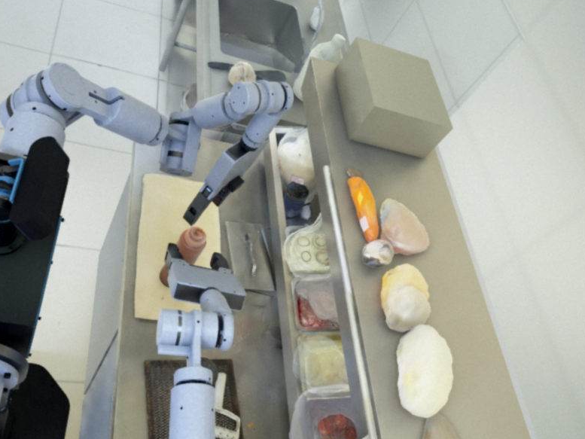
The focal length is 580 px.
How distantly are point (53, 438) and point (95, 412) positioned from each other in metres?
0.205

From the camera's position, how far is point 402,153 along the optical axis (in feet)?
5.376

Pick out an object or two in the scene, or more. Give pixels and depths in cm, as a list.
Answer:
- box (388,117): 151.2 cm
- dark mesh screen (150,414): 139.3 cm
- flat metal lid (248,257): 178.8 cm

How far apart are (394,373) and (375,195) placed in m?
0.472

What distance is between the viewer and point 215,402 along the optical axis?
1457mm

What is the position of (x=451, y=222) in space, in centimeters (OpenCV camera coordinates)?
(42.1, 0.7, 156.1)

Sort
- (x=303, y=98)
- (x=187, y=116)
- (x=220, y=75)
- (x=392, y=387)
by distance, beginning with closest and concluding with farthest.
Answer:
(x=392, y=387)
(x=187, y=116)
(x=303, y=98)
(x=220, y=75)

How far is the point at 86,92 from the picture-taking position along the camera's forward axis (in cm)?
119.5

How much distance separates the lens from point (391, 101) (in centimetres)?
152.0

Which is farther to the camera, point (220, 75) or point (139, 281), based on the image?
point (220, 75)

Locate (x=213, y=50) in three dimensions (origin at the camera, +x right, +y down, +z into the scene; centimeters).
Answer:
(-32.0, -68.7, 230.4)

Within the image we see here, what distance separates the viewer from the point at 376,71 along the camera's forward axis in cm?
157.0

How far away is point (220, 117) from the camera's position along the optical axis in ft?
4.290

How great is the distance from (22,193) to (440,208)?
3.661ft

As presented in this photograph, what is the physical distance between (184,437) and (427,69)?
1.251 meters

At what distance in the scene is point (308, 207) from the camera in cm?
186.9

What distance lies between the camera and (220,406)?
1455 mm

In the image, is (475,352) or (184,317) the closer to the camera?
(184,317)
